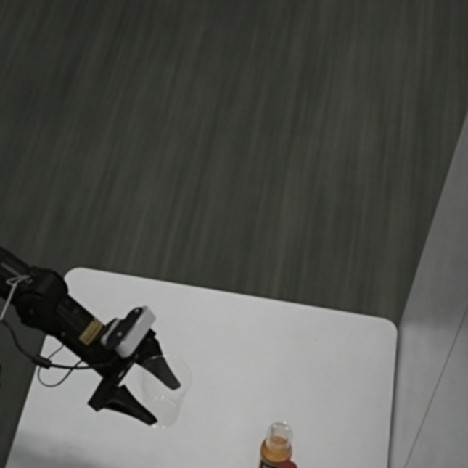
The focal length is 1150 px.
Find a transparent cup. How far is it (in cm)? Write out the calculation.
Position in the image: (161, 389)
Edge pixels: (140, 391), (187, 391)
Size in pixels = 187 − 140 = 47 px
Physical size ≈ 6.5 cm
Distance from the camera = focal length × physical size ÷ size in pixels = 1150 × 6.5 ÷ 47 = 159.0 cm
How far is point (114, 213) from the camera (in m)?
3.13
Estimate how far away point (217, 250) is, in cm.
309.6
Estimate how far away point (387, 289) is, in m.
3.08
